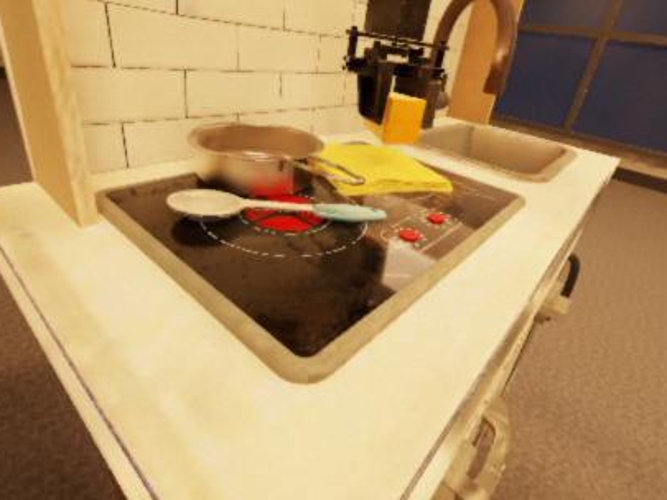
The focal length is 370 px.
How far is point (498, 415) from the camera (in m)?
0.302
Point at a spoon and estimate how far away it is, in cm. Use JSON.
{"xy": [214, 203], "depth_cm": 23.0}
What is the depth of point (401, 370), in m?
0.143
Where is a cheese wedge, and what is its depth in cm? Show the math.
Location: (405, 112)
Opposite edges: (387, 144), (399, 93)
Span in the image = √((399 − 387)² + (144 − 93)²) = 52 px
Physical span ≈ 4.3 cm
Depth = focal length × physical span / span in the image = 370 × 4.3 / 52 = 30.6 cm
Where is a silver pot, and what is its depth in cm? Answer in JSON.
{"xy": [223, 165], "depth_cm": 24.3}
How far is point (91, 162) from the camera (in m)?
0.261
